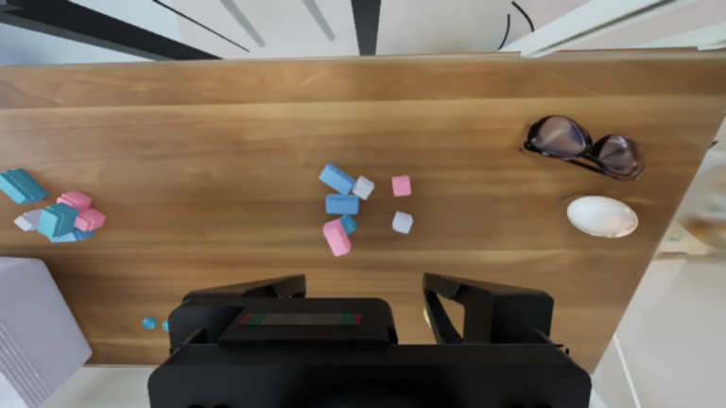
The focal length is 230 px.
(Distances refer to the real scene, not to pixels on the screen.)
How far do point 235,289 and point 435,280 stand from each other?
0.096 metres

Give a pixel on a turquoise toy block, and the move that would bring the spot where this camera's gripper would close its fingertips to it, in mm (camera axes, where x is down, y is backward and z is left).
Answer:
[14,183], offset (-80, -132, 434)

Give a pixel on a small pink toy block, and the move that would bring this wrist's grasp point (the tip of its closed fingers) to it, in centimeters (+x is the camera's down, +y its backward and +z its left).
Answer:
(86, 219), offset (-3.4, -14.8, 36.3)

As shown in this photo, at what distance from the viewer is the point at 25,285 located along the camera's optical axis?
329 millimetres

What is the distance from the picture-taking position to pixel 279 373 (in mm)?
53

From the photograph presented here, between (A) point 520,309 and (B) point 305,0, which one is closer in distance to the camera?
(A) point 520,309

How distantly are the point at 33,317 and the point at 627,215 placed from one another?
0.792 metres

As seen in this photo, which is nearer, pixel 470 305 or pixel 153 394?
pixel 153 394

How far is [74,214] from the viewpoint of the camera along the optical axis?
0.964 ft

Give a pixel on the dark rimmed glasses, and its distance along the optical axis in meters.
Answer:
[548,136], 0.256 meters

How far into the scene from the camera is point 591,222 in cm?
26.6

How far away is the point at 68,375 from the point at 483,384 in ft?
2.151

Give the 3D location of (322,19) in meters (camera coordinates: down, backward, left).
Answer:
(-0.555, -0.697, 0.121)

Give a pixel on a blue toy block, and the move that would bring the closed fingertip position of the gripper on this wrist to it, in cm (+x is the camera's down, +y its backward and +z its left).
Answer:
[352, 205], offset (-5.3, -12.7, 1.5)

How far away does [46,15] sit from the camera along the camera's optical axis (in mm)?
320

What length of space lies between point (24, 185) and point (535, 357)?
530 mm

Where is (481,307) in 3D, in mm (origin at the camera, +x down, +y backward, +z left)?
(39, -86, -44)

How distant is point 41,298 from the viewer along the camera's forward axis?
0.346 m

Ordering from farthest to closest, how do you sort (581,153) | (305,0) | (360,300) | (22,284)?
1. (305,0)
2. (22,284)
3. (581,153)
4. (360,300)

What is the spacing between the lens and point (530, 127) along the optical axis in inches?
10.27

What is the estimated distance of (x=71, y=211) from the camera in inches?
11.42
